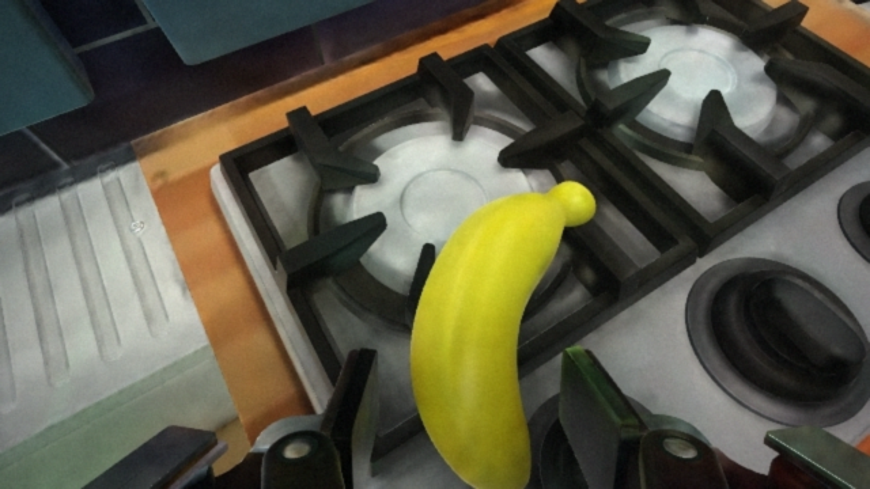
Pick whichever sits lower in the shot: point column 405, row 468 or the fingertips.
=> point column 405, row 468
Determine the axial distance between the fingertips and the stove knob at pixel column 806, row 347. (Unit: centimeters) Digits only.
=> 1.6
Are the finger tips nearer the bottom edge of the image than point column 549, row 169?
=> yes
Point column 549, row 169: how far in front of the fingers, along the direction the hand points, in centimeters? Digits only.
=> 8.3
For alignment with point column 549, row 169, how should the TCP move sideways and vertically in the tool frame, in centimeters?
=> right by 4.0 / up by 5.0
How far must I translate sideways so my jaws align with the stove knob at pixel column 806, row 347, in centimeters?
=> right by 10.5
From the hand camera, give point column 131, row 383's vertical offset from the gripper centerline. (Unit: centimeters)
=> down by 2.4
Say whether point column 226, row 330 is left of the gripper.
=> yes
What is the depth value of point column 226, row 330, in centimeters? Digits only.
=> 17.4
